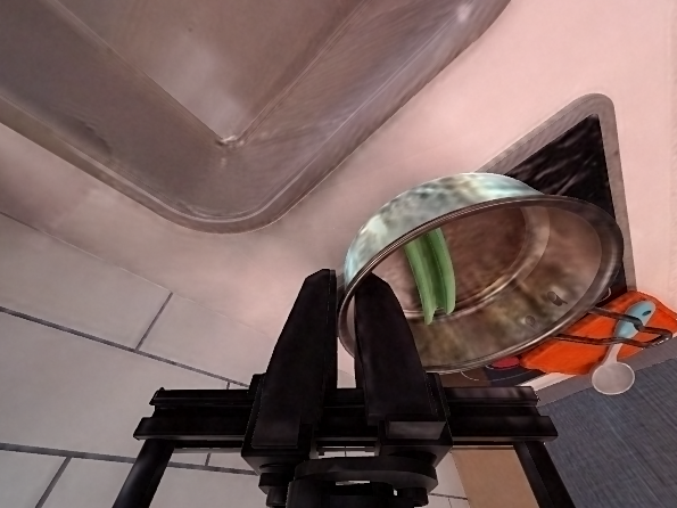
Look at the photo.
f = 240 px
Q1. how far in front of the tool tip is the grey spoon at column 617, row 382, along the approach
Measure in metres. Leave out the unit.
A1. 0.045

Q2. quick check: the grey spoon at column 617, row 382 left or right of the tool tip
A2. right

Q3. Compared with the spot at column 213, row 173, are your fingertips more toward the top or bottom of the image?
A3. bottom

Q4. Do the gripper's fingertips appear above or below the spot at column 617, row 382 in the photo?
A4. above

